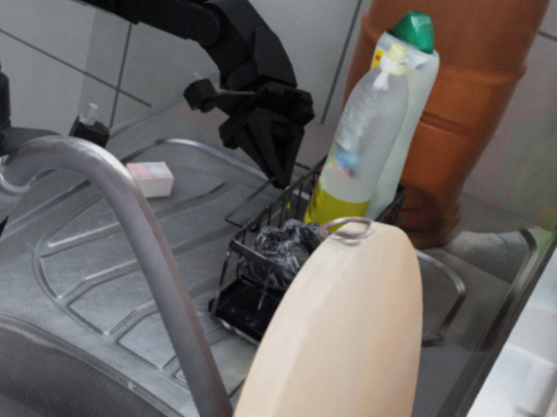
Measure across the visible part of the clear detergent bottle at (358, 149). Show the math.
Physical size ≈ 5.5 cm
Endpoints: (333, 140), (386, 161)
Apparent size = sqrt((386 - 333)^2 + (161 - 140)^2) = 57 px
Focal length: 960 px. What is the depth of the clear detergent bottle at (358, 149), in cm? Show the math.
Distance from the camera = focal length * physical size / apparent size = 960 * 5.5 / 57 = 92.6 cm
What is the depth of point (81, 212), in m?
1.036
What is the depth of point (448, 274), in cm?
108.1
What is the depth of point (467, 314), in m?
1.017
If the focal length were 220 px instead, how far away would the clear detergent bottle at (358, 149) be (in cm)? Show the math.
Distance from the camera = focal length * physical size / apparent size = 220 * 5.5 / 57 = 21.2 cm
